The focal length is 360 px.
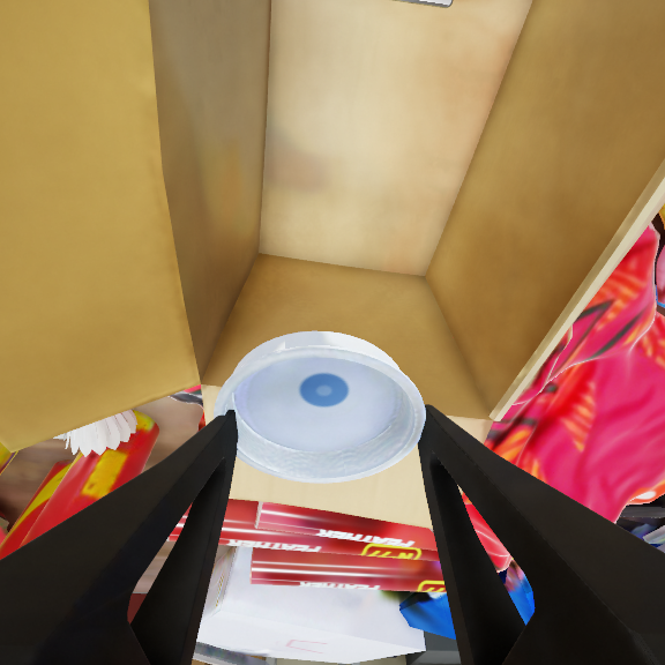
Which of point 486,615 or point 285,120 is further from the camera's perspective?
point 285,120

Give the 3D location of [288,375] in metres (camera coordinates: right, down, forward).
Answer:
(-0.014, 0.014, 0.112)

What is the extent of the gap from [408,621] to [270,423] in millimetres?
758

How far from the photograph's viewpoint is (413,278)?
27.6 cm

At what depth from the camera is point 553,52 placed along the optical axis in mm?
161

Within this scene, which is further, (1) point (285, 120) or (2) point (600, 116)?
(1) point (285, 120)

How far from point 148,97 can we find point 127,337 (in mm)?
75

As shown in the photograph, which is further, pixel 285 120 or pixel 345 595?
pixel 345 595

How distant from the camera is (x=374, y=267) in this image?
0.909ft

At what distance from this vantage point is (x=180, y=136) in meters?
0.111

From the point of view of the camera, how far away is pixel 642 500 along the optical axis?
30.6 centimetres

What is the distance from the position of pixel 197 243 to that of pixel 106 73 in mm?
63

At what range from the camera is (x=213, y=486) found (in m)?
0.101

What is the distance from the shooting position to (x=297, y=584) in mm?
529

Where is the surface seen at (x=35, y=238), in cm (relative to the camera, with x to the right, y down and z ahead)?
(-7.7, -2.4, 9.1)

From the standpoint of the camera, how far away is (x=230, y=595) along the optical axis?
0.540 metres

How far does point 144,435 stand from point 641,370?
449 mm
